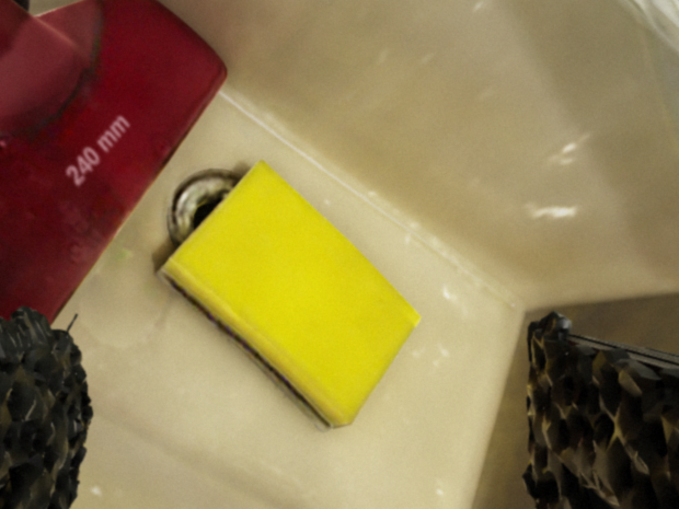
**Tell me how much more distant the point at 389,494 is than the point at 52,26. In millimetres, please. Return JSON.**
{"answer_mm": 78}

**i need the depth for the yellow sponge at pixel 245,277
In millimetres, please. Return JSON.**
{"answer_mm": 394}

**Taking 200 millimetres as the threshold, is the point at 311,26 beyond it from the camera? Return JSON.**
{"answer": true}

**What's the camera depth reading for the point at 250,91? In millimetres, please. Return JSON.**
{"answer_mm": 435}

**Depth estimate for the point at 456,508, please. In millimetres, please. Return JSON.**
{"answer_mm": 446}

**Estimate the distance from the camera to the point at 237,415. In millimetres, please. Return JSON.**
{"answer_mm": 402}

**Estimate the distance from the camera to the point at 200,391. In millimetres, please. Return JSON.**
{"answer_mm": 396}

